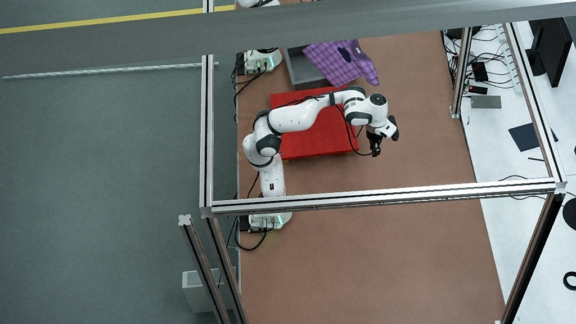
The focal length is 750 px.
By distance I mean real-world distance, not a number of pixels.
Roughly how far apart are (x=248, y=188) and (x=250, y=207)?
1448 millimetres

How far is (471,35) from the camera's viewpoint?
3521mm

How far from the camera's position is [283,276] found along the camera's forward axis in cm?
356.6

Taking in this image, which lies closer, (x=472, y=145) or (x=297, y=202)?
(x=297, y=202)

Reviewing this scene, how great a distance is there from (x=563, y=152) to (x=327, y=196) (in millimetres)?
1925

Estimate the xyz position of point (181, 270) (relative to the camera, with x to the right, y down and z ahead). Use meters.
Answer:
(-0.637, 0.650, 4.485)

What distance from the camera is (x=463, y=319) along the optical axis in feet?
11.06

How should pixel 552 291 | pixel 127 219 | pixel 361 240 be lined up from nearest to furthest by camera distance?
pixel 552 291, pixel 361 240, pixel 127 219

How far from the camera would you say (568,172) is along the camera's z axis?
3769mm

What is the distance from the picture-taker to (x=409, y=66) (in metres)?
4.25

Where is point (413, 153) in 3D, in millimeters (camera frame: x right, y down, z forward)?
(658, -46, 3909)

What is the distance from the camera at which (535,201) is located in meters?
3.69

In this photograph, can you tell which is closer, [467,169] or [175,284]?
[467,169]

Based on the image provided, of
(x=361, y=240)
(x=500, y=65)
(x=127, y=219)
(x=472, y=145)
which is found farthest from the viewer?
(x=127, y=219)

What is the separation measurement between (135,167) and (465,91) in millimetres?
2199

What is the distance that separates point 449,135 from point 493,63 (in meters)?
0.58

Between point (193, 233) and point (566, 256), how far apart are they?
75.75 inches

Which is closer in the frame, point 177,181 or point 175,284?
point 175,284

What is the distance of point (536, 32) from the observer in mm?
4016

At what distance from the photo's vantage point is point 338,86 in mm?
4069

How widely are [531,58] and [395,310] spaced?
1681 millimetres

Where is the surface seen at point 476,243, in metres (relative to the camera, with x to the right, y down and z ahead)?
(0.902, 0.390, 3.581)

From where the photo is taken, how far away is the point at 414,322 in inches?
133.08
